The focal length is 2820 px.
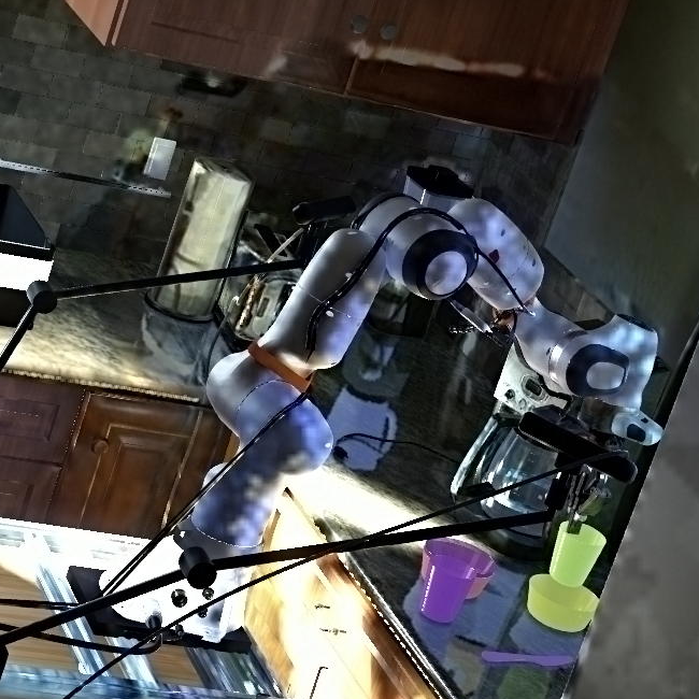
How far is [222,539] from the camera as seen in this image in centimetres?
413.8

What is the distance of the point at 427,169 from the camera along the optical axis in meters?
5.531

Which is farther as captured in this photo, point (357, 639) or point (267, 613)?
point (267, 613)

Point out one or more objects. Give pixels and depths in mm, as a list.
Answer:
- purple cup [439, 582]: 4300 mm
- paper towel roll [216, 197]: 5175 mm
- green cup [570, 556]: 4420 mm

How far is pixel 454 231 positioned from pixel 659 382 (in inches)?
29.72

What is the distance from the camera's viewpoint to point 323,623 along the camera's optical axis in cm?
457.9

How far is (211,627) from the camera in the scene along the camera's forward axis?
13.687 feet

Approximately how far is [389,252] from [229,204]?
45.35 inches

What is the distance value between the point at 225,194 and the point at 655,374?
0.951 metres

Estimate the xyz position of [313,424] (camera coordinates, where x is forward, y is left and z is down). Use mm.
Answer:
(4035, 52, 107)

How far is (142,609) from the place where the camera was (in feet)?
13.557

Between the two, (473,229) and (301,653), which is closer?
(473,229)

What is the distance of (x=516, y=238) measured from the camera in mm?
4154

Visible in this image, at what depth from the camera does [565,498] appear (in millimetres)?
3785

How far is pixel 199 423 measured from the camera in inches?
194.96

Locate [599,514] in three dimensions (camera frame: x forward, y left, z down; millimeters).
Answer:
(4743, -420, 278)

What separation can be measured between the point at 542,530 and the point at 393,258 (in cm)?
79.5

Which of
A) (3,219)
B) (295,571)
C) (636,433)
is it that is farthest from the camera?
(3,219)
